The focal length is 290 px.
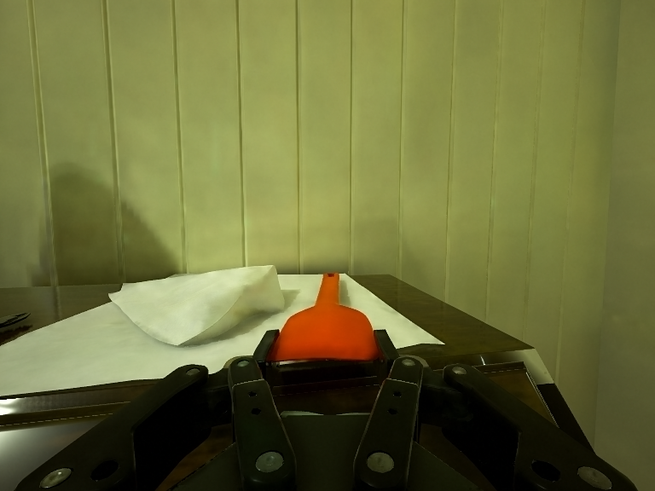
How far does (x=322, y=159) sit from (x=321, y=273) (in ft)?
0.583

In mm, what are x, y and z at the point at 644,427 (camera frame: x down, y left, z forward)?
(325, -565, 522)

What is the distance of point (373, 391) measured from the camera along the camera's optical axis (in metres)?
0.161

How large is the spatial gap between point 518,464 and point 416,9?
584mm

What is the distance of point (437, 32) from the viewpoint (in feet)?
1.544

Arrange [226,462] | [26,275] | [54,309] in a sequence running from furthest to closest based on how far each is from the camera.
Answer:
[26,275] → [54,309] → [226,462]

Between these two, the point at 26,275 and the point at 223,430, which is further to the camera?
the point at 26,275

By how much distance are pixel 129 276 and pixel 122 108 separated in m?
0.230

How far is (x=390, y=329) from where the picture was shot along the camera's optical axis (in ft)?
0.760

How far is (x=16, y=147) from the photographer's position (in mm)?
377

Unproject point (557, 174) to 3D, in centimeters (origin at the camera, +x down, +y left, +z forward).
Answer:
(-13.1, -42.2, 53.8)

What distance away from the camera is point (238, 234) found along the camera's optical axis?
43.9 cm

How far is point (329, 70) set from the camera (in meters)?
0.444

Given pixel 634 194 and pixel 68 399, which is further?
pixel 634 194

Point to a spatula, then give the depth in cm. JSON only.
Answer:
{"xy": [324, 325], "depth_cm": 17.1}

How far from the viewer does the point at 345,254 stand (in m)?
0.474

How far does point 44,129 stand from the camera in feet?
1.252

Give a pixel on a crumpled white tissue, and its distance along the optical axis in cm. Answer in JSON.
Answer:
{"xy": [258, 289], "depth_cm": 25.5}

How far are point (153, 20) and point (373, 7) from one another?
316mm
